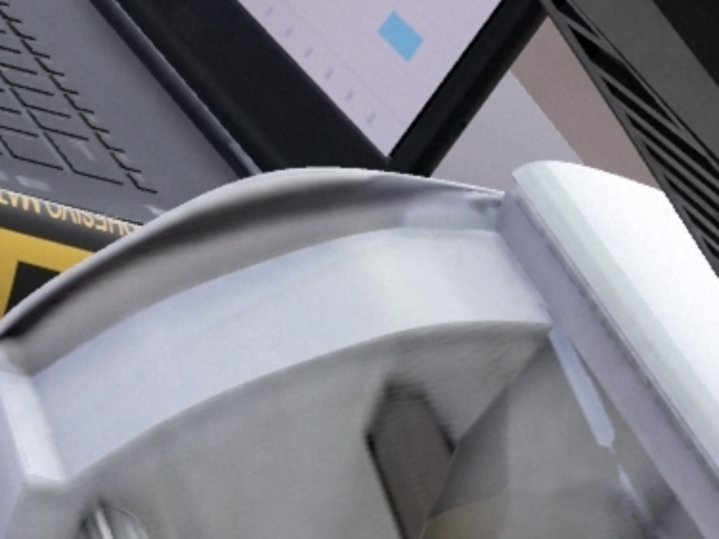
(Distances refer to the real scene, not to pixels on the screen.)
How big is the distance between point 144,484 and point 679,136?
0.598 metres

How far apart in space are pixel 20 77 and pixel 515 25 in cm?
17.1

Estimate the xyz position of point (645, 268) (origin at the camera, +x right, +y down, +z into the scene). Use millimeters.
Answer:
(62, 0, 919)

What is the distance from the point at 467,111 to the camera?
1.254 meters

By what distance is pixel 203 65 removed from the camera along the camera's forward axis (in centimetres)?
139.4

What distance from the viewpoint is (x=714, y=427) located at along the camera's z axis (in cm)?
83.5

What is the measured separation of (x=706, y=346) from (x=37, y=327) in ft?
0.572

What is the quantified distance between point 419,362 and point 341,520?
40 mm

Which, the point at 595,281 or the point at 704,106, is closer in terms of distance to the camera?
the point at 704,106

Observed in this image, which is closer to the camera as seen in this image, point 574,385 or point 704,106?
point 704,106

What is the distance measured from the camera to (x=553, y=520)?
96.1cm

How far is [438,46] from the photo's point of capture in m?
1.282

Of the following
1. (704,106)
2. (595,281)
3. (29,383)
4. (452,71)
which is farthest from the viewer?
(452,71)

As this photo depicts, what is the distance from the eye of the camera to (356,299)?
37.17 inches

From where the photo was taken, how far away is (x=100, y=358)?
0.964 meters

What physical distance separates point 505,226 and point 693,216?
0.625m

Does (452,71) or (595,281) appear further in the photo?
(452,71)

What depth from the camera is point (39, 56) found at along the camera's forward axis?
1.366 metres

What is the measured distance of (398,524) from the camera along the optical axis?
3.080 feet

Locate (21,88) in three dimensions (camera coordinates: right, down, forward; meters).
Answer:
(-0.104, -0.056, 1.320)

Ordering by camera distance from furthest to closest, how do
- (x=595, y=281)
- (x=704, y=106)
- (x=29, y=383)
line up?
1. (x=29, y=383)
2. (x=595, y=281)
3. (x=704, y=106)

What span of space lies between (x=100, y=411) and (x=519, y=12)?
1.136ft

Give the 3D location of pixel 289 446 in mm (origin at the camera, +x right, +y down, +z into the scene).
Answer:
(-15, 39, 927)
